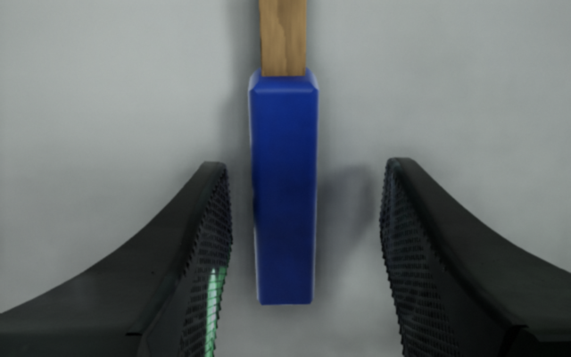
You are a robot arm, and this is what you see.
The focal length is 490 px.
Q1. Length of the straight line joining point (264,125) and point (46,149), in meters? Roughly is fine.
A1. 0.06 meters

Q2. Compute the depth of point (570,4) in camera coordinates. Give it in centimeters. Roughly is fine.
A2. 12 centimeters

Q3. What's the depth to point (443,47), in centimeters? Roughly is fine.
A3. 12 centimeters

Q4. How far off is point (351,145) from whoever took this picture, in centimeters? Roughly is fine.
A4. 13 centimeters

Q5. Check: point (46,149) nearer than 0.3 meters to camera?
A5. yes

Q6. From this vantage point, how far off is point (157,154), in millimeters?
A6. 133 millimeters

